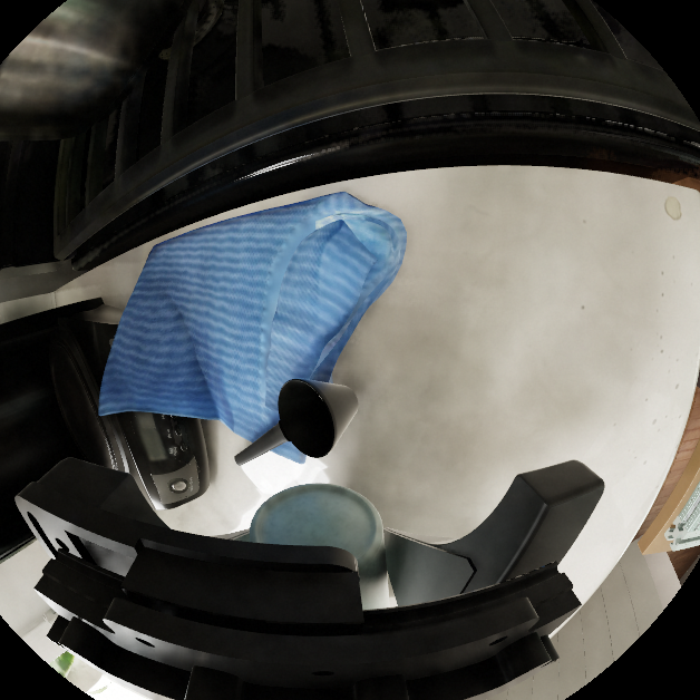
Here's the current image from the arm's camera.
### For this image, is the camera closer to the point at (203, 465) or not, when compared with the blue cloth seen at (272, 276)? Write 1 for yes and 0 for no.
0

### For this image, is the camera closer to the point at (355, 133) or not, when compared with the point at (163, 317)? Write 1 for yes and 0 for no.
1

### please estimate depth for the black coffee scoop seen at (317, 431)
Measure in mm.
132

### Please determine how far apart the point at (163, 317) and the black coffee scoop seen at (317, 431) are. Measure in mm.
120

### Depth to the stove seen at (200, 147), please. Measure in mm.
94

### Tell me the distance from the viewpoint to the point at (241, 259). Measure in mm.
142

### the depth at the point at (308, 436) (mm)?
130

